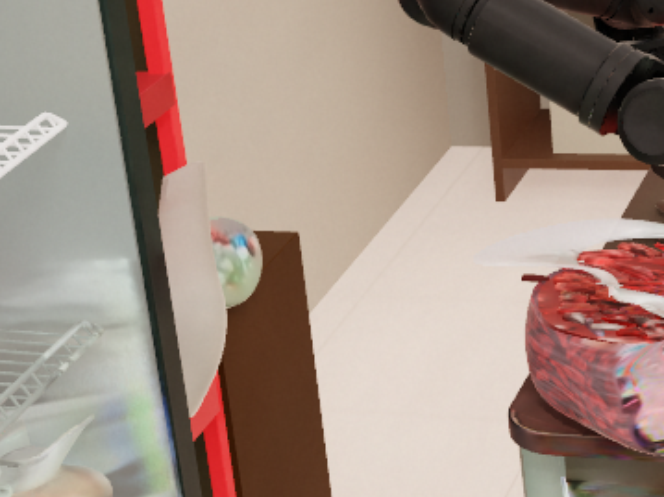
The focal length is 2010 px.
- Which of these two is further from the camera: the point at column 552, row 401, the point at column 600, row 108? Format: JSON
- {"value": "point at column 552, row 401"}
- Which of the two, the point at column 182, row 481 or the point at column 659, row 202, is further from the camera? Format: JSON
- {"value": "point at column 659, row 202"}
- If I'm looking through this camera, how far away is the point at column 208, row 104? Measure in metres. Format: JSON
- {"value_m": 4.11}
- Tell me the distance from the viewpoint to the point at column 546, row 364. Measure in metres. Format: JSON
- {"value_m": 2.36}
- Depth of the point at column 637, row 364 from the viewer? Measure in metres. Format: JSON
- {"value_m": 2.27}
